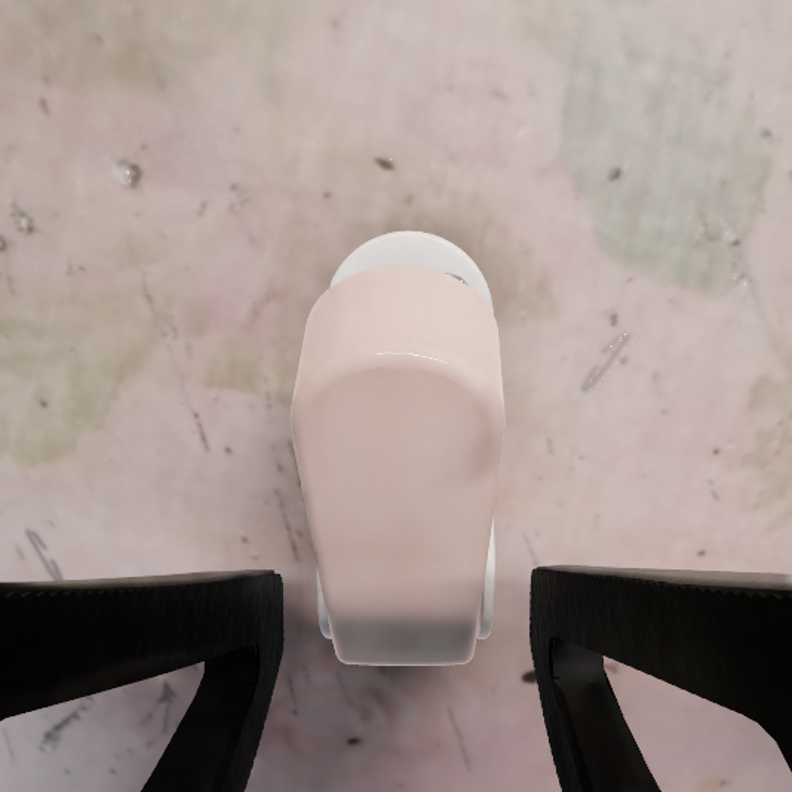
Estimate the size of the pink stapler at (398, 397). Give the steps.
True size: about 6.4 cm
Endpoints: (398, 231), (398, 665)
Size in the image = 665 - 231 = 434 px
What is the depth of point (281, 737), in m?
0.125
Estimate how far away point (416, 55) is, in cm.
8.7
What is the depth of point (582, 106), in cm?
8.9
